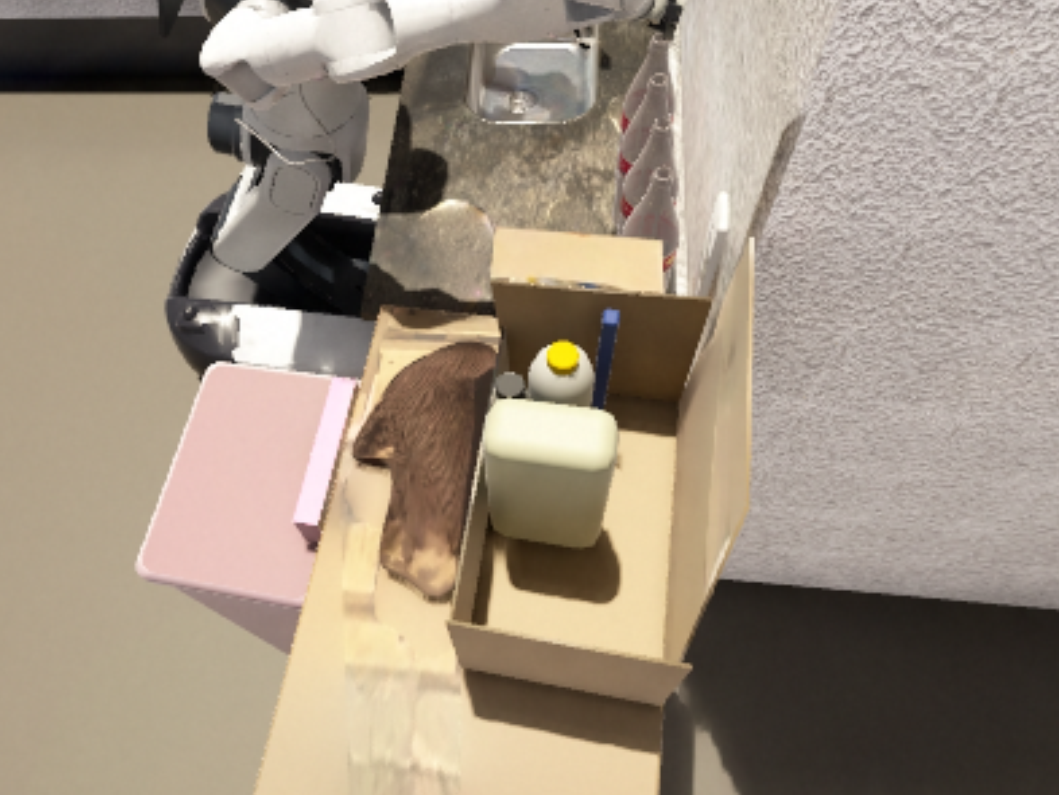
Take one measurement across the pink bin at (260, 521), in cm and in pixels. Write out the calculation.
Actual span ≈ 42.7 cm
Opposite edges: (212, 610), (276, 369)
Span in pixels = √((276 - 212)² + (610 - 369)²) = 249 px
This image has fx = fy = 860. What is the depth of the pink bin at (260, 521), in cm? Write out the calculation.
Depth = focal length × actual span / span in pixels = 860 × 42.7 / 249 = 147.5 cm
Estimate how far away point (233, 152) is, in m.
1.821
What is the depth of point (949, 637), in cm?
193.0
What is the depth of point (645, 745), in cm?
105.8
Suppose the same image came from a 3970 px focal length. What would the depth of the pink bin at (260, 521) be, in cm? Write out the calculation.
Depth = focal length × actual span / span in pixels = 3970 × 42.7 / 249 = 680.8 cm
